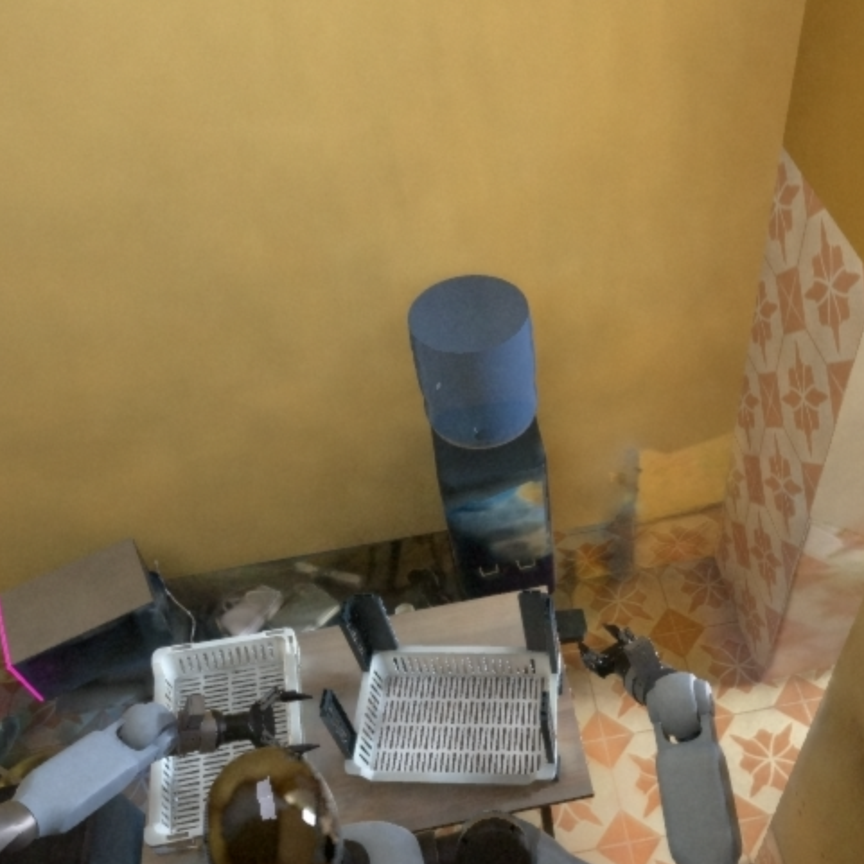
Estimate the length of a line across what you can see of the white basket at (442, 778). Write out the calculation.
Actual span ≈ 29.0 cm
Opposite edges: (451, 646), (451, 784)
Span in the image = 784 − 646 = 138 px
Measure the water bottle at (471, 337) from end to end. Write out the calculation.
Actual span ≈ 38.3 cm
Opposite edges: (460, 276), (491, 446)
Span in the image = √((491 − 460)² + (446 − 276)²) = 173 px
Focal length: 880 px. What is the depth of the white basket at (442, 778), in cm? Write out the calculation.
Distance = focal length × actual span / span in the image = 880 × 29.0 / 138 = 184.9 cm
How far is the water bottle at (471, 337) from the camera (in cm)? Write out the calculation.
Distance = focal length × actual span / span in the image = 880 × 38.3 / 173 = 194.8 cm
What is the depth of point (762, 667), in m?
2.659
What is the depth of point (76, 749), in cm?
141.5
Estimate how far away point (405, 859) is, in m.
1.127
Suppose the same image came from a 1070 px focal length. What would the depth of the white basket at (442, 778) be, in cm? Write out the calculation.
Distance = focal length × actual span / span in the image = 1070 × 29.0 / 138 = 224.9 cm
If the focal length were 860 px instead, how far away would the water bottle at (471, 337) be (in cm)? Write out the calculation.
Distance = focal length × actual span / span in the image = 860 × 38.3 / 173 = 190.4 cm
